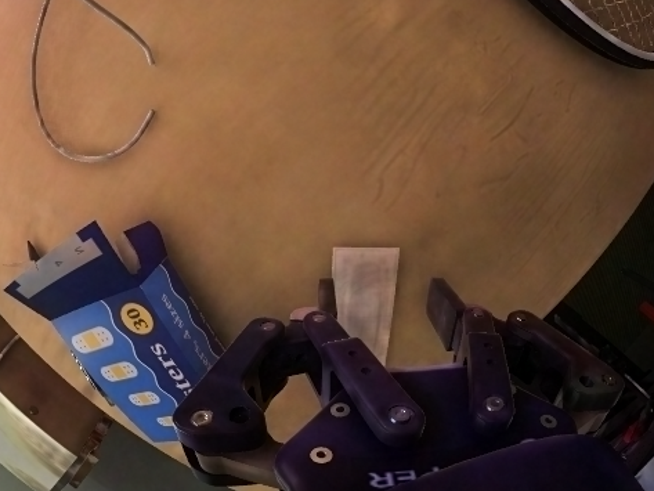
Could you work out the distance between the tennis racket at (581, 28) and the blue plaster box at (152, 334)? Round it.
That's roughly 28cm.

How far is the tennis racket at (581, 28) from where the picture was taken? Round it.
The camera is 12cm from the tennis racket at (581, 28).

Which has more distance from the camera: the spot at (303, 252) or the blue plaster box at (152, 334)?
Farther: the spot at (303, 252)

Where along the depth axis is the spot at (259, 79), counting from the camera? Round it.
14cm or so.

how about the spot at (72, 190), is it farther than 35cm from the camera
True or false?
False.

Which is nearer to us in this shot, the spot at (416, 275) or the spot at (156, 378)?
The spot at (156, 378), by the look of it.

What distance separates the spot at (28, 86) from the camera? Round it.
Estimated at 13cm.

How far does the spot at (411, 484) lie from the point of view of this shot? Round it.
4cm from the camera.

